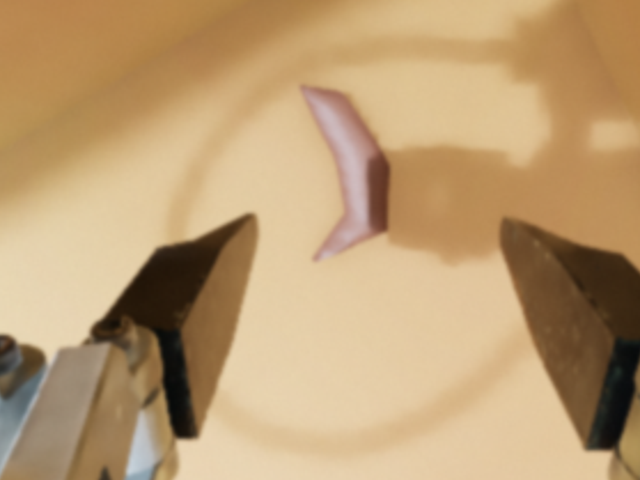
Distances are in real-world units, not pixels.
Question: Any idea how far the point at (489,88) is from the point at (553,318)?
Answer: 13.5 cm.

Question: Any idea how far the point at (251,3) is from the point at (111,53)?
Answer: 5.5 cm.

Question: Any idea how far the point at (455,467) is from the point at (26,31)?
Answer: 21.6 cm.

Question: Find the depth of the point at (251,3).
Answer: 20.8 cm.

